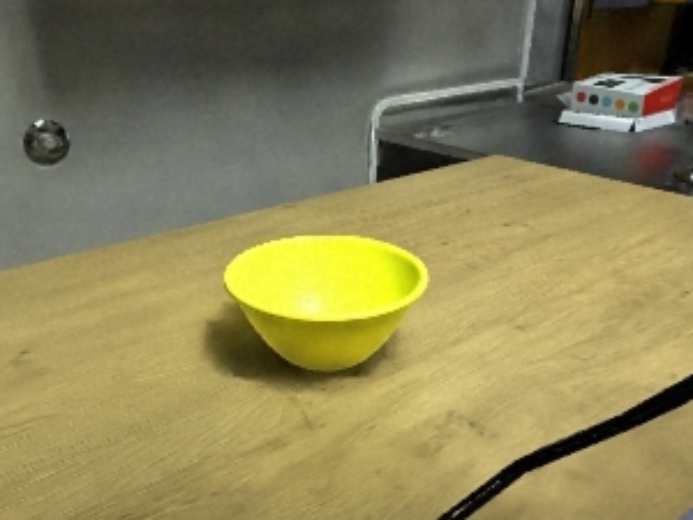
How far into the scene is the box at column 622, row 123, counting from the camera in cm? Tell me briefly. It's about 143.6 centimetres away.
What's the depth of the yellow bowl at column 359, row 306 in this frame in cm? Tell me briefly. 59.8 centimetres from the camera.
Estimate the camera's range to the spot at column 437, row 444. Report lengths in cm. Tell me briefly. The spot at column 437, row 444 sits about 44.9 centimetres away.
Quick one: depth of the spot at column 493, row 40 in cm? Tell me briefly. Roughly 170.8 centimetres from the viewpoint.
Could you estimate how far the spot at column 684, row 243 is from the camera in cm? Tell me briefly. It's about 80.8 centimetres away.
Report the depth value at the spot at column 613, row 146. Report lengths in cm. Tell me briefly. It's 130.7 centimetres away.
